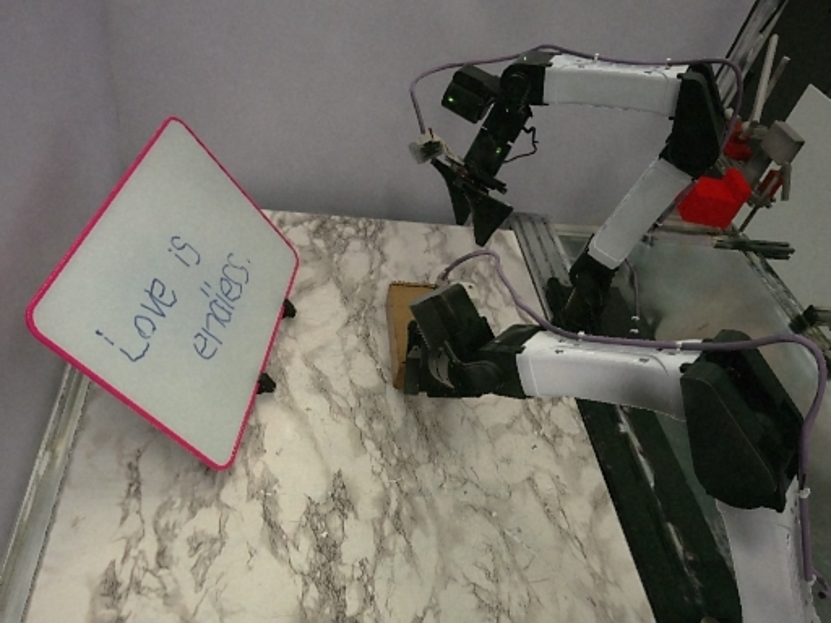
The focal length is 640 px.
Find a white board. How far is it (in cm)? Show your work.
Pixel: (177, 227)
Edge pixels: (92, 217), (270, 348)
Span in pixels = √((270 − 92)² + (348 − 217)²) = 221 px
Real span ≈ 29.9 cm
Distance = focal length × real span / span in pixels = 640 × 29.9 / 221 = 86.6 cm
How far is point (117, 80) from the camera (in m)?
1.03
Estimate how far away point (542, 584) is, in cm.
78.5
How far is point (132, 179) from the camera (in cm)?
79.7
